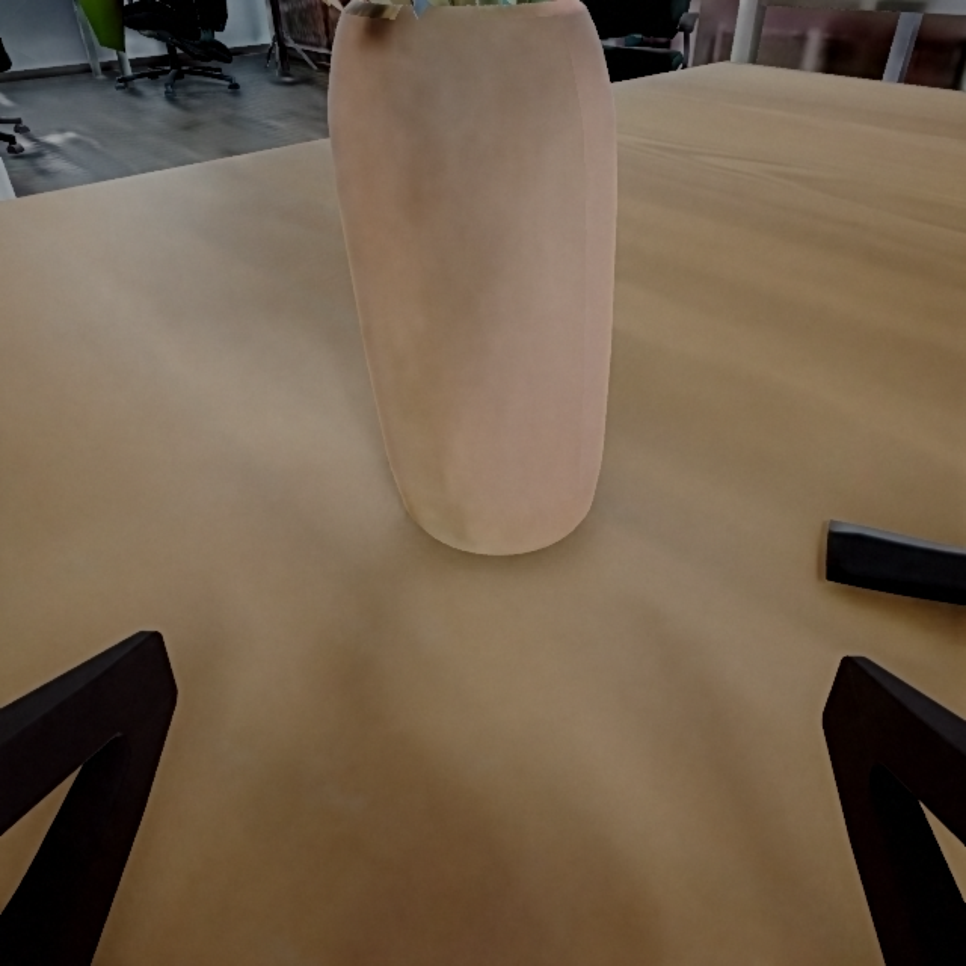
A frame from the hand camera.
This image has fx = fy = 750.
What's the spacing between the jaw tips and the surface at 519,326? 6.9 cm, roughly.
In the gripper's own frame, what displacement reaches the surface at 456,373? Shift 1.0 cm left, 2.3 cm up and 6.1 cm forward.
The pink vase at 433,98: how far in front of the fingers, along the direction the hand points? Still 5.8 cm.
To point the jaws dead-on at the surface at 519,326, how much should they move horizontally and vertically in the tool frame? The in-plane displacement from the gripper axis to the surface at 519,326 amounts to 0.3 cm right and 3.3 cm up.
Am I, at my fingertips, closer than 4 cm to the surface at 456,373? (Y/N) N
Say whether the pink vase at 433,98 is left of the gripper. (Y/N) Y
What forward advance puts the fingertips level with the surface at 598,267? The surface at 598,267: 7.1 cm.
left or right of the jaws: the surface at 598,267 For the surface at 598,267, it's right.
